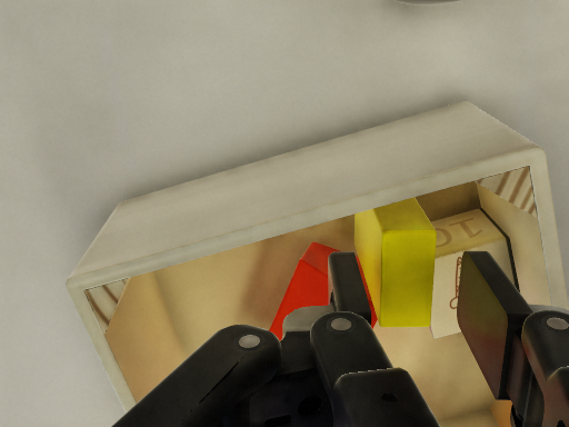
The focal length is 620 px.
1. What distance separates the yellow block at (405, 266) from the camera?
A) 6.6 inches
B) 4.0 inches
A)
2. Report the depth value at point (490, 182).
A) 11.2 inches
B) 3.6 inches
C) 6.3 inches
C)
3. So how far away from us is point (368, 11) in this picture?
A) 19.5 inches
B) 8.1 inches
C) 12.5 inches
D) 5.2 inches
B)
